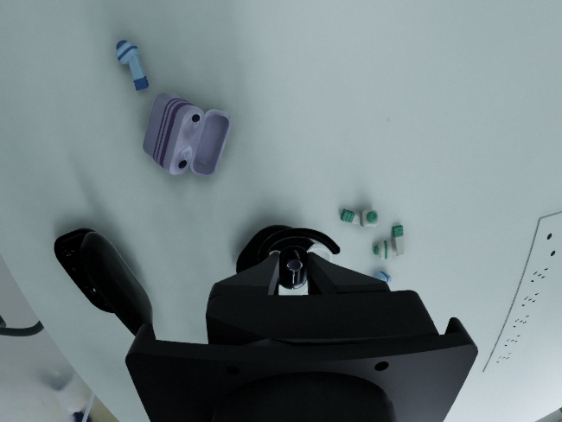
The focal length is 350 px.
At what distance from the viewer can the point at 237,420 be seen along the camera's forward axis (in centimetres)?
7.8

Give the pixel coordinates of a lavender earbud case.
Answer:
(202, 141)

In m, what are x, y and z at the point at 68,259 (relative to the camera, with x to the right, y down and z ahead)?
(-0.188, 0.047, 0.271)

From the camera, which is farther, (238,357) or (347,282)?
(347,282)

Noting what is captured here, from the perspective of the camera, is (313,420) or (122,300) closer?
(313,420)

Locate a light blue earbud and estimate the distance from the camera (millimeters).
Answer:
(128, 49), 195 millimeters

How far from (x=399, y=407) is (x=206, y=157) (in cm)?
20.0

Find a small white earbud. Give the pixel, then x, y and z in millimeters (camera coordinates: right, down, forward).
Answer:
(398, 248), at (100, 33, 288)

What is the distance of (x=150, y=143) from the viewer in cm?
22.1

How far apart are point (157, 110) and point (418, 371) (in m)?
0.20

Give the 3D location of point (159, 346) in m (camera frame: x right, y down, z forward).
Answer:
(-0.033, 0.038, 0.088)

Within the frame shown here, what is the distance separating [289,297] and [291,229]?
0.236 feet

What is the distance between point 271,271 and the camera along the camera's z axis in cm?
13.6

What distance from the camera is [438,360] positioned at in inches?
3.43

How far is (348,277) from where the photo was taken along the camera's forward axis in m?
0.13

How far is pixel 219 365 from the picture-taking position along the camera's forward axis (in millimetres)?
86

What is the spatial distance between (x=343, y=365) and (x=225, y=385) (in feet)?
0.11

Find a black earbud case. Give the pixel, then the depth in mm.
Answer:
[105,266], 223 mm

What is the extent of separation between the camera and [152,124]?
217 mm

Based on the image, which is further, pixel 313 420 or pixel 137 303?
pixel 137 303

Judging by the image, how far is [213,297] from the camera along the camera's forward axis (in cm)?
11.0
